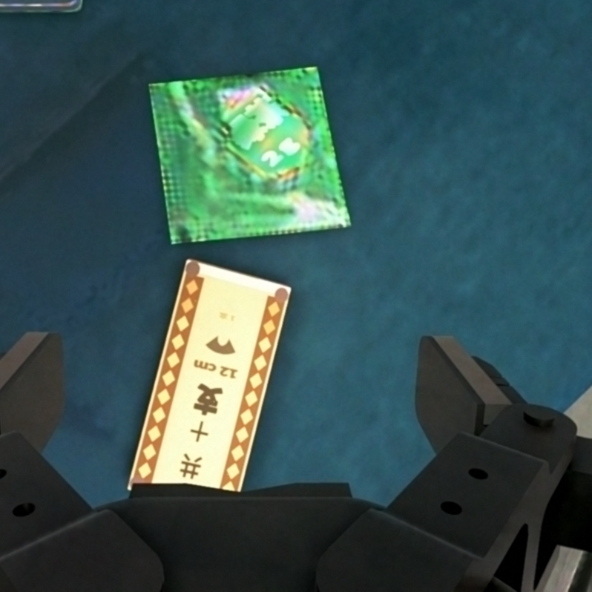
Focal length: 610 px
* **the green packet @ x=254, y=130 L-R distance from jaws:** 5 mm to the right.
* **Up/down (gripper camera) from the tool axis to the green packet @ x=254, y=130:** Up.
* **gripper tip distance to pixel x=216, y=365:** 165 mm.
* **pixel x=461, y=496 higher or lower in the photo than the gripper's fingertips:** Lower.
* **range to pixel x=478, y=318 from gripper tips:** 229 mm.
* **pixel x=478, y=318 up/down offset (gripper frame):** 56 mm down.
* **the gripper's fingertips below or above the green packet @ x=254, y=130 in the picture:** Below.
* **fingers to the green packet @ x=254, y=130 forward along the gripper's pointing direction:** 191 mm.
